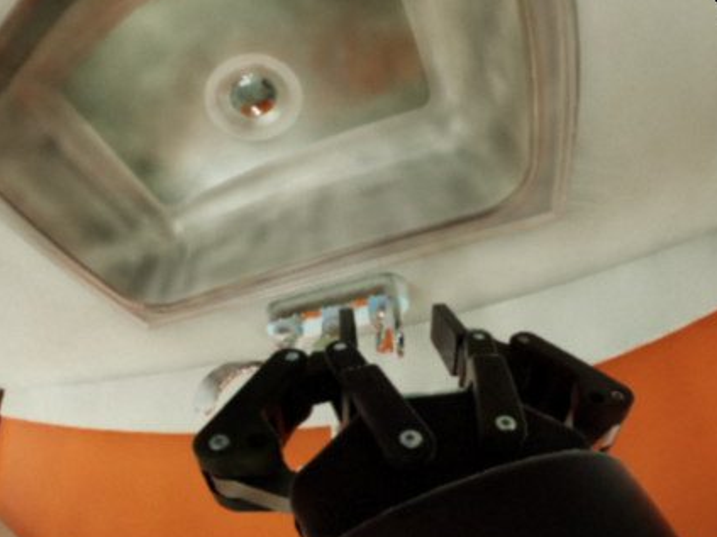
aim check on the spot at pixel 292,187, tolerance 5 centimeters
nope
aim check on the faucet handle @ 385,341, tolerance 3 centimeters
nope
The gripper should point straight at the spot at pixel 322,9. How far must it move in each in-plane direction in centimeters?
left: 3.8 centimeters; up: 21.7 centimeters
